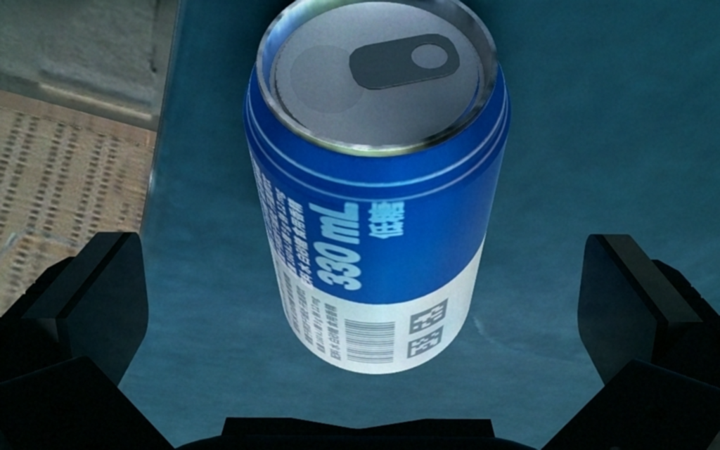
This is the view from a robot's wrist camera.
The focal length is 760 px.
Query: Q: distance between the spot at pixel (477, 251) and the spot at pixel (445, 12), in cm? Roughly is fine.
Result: 6 cm.
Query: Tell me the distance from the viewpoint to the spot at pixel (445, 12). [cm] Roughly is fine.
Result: 18 cm.
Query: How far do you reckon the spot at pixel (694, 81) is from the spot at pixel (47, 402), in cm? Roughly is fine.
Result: 20 cm.
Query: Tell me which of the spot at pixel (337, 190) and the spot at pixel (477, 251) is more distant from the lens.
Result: The spot at pixel (477, 251).
